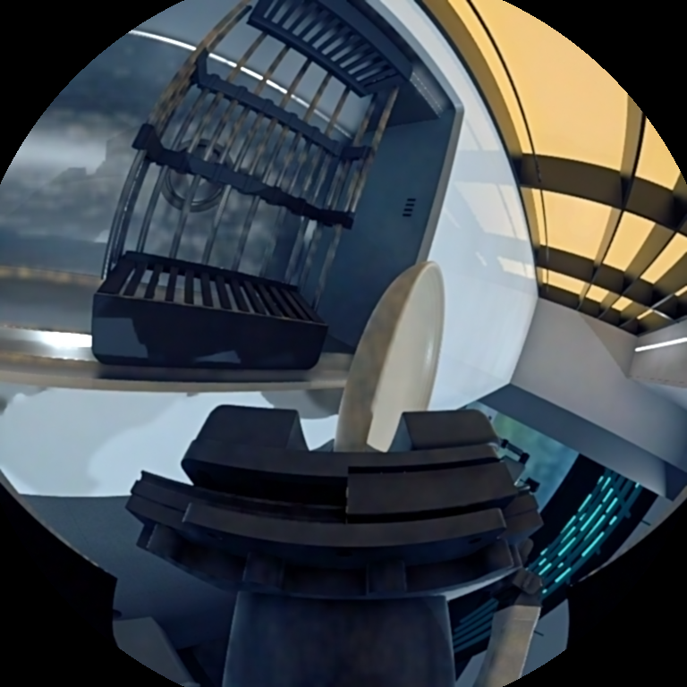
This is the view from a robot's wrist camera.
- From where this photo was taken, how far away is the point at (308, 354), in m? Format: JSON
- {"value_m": 0.258}
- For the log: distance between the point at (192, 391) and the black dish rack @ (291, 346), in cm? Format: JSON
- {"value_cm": 10.5}
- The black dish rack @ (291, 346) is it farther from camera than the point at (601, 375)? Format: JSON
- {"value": false}
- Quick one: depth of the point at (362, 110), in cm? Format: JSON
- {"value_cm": 30.6}
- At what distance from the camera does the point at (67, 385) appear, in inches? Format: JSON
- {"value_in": 3.6}
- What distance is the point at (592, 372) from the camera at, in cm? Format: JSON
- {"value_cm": 104.6}
